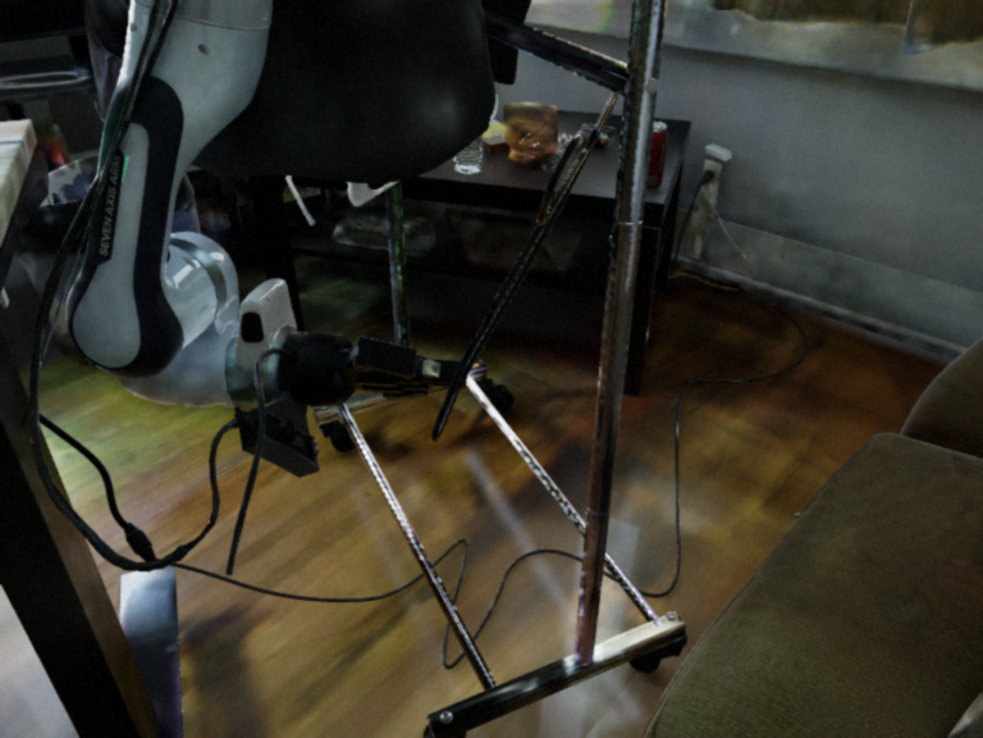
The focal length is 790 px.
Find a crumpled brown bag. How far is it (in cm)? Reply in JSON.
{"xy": [529, 137], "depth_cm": 165.9}
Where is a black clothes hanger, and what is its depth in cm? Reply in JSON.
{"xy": [480, 344], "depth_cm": 77.9}
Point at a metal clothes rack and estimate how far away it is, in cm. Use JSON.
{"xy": [621, 274], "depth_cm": 72.8}
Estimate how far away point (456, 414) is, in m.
1.70
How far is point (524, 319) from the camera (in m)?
2.03
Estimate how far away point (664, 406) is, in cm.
172.9
